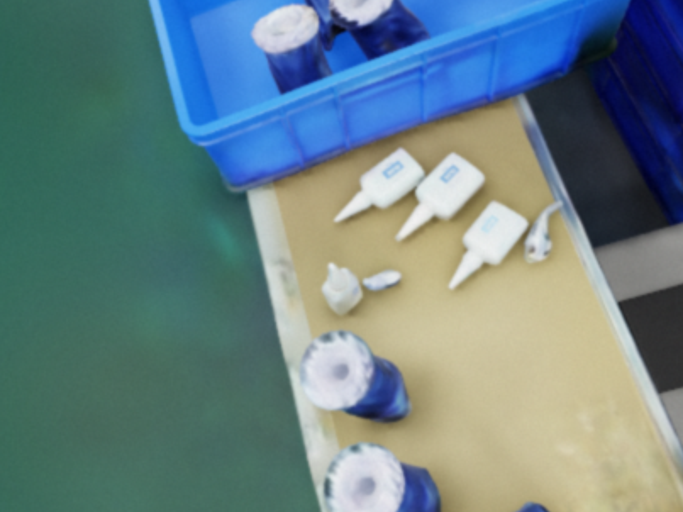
[request] what is distance of the point at (26, 446) to the camera
Report lengths in centimetres.
[reply] 89.9
[request] How much distance separates the camera from the point at (341, 66), in centimetres?
[reply] 102.8
[request] How far back from the lens is the point at (634, 97), in centimetres?
[reply] 167.3
[request] Is the separation between the point at (43, 212) and the camera under 40 cm?
[reply] no
[request] Camera-to-point at (0, 511) range, in centimetres?
[reply] 87.2
[request] Camera distance of the point at (395, 214), in centimetres?
[reply] 94.2
[request] Now find how far the point at (341, 66) is from the point at (43, 212). Report lengths in centimetres.
[reply] 52.1
[request] the point at (366, 370) further than 32 cm from cam
[reply] yes
